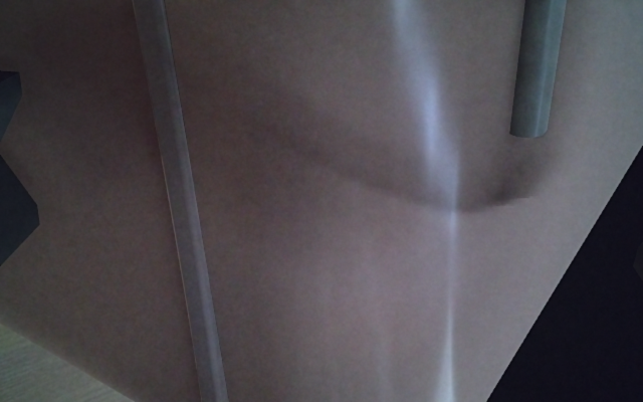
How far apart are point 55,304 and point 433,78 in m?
0.08

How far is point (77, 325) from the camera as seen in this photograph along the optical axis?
116 millimetres

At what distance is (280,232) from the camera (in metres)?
0.07

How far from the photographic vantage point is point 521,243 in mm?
104

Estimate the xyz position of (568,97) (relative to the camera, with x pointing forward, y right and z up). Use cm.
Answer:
(10.3, 3.6, 1.5)

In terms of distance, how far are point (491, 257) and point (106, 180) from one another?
0.168 ft

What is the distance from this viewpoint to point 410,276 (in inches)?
3.09

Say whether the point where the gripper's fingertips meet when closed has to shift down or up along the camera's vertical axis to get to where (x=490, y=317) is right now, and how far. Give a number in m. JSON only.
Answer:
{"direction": "down", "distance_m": 0.027}

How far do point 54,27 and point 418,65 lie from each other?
4.4 cm

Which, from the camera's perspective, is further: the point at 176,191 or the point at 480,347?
the point at 480,347

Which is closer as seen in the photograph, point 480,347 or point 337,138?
point 337,138

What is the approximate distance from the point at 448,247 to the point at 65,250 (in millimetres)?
60

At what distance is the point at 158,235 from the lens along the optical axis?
90 mm

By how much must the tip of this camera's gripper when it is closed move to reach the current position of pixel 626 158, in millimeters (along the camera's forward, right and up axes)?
(59, 69, -1)

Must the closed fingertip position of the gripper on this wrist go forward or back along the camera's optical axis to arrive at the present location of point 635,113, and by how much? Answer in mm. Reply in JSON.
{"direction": "forward", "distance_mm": 52}

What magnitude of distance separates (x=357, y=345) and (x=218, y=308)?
0.73 inches

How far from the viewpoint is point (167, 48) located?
0.07 metres

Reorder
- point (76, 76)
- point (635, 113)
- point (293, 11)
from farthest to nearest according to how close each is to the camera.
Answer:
point (635, 113)
point (76, 76)
point (293, 11)

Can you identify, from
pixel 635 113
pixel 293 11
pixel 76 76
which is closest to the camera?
pixel 293 11

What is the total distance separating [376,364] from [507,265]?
2.8 centimetres

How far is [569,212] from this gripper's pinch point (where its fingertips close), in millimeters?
48

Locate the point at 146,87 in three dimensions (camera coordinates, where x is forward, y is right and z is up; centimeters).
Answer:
(7.8, -1.9, 1.3)

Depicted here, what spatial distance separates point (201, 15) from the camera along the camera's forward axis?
66 millimetres

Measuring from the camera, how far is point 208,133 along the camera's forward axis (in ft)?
0.24

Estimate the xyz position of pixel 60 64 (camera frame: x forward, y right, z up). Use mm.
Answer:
(85, -31, 16)

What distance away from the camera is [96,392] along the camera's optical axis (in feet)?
0.86

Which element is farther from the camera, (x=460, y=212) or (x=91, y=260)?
(x=91, y=260)
